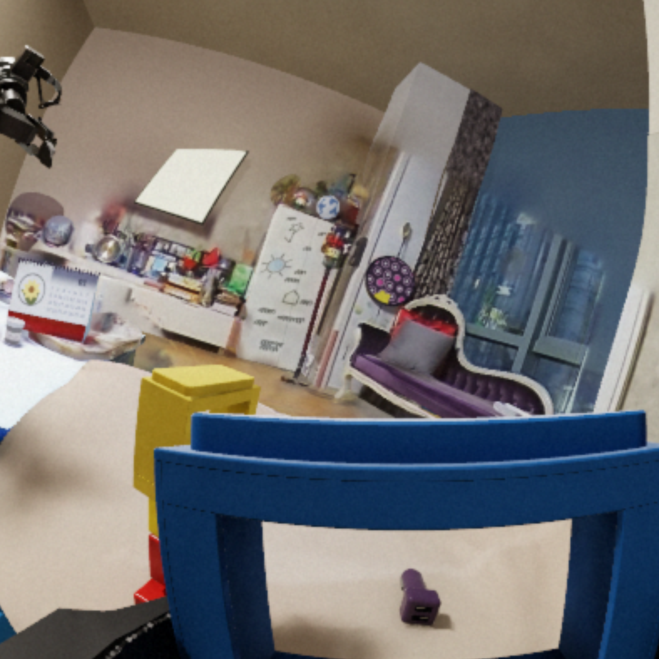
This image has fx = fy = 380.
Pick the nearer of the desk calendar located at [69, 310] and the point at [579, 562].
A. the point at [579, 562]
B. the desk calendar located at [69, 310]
A. the point at [579, 562]

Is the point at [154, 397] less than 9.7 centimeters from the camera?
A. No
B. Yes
A. No

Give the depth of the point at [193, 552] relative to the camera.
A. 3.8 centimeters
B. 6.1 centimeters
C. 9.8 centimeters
A. 3.8 centimeters

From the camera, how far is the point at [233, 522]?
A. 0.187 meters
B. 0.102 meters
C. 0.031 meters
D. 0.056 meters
D. 0.056 meters

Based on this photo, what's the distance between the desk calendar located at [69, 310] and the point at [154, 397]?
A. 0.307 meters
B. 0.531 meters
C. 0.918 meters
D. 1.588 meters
C. 0.918 meters

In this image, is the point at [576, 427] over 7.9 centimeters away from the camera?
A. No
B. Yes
A. No

